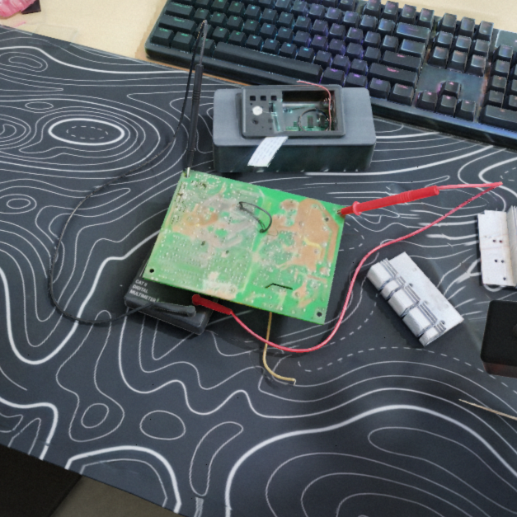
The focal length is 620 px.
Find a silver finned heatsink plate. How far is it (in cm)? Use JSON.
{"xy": [514, 248], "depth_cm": 53.9}
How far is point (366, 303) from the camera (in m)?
0.526
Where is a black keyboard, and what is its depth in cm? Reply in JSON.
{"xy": [354, 44], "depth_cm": 65.0}
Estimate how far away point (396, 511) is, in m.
0.440
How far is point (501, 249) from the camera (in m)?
0.546
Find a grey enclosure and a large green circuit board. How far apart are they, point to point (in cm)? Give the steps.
Grey enclosure: at (249, 112), depth ≈ 57.7 cm
Large green circuit board: at (217, 231), depth ≈ 50.9 cm
Offset in the image plane ≈ 11.2 cm
Depth offset = 57.7 - 50.9 = 6.8 cm
Straight-line distance = √(offset in the image plane² + depth offset²) = √(11.2² + 6.8²) = 13.1 cm
